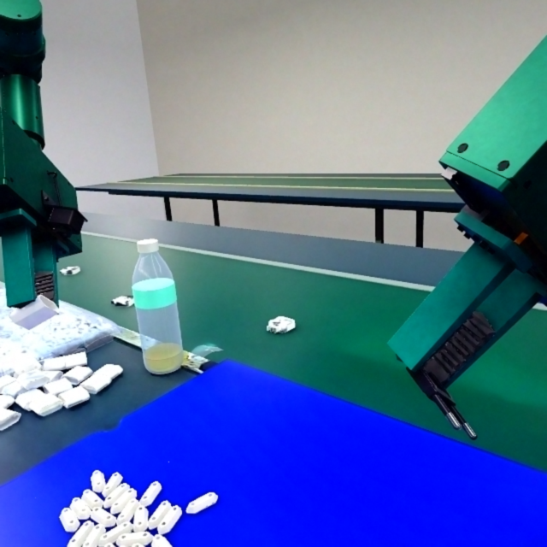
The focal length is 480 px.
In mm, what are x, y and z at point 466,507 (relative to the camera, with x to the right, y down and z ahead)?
(173, 210, 433)

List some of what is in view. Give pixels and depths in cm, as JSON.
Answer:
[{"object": "clear bottle", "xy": [153, 292], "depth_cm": 69.4}, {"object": "white housing", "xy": [44, 310], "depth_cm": 44.6}]

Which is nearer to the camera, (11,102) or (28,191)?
(28,191)

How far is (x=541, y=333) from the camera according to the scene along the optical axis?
0.783 meters

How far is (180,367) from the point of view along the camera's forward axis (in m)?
0.752

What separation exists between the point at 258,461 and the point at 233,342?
12.92 inches

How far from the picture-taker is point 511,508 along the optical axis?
0.426 meters

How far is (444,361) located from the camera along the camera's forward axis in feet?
0.926

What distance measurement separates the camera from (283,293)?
106.7cm

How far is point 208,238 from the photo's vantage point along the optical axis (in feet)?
5.623

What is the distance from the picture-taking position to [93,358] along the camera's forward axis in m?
0.811

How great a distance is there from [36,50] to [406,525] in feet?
2.006

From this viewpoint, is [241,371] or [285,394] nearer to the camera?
[285,394]

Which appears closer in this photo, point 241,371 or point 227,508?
point 227,508

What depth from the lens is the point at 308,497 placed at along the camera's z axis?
463 millimetres

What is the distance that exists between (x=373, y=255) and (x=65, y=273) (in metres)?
0.863

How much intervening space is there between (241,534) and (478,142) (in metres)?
0.376

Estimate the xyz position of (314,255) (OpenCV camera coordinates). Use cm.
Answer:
(11.9, -5.3, 138.6)
